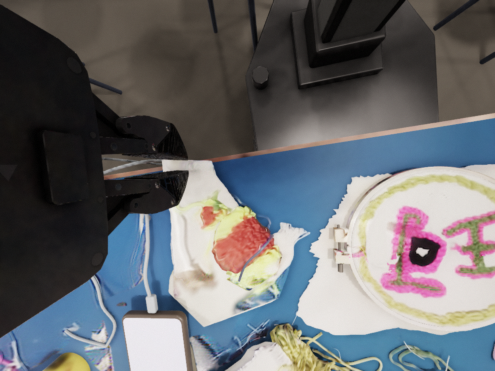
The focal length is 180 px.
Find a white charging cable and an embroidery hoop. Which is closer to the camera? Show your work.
White charging cable: pixel (147, 224), depth ≈ 20.5 cm
Embroidery hoop: pixel (436, 224), depth ≈ 17.3 cm
Depths: 17.3 < 20.5
Answer: embroidery hoop
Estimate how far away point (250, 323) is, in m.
0.228
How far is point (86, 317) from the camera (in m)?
0.252
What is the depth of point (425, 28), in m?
0.548
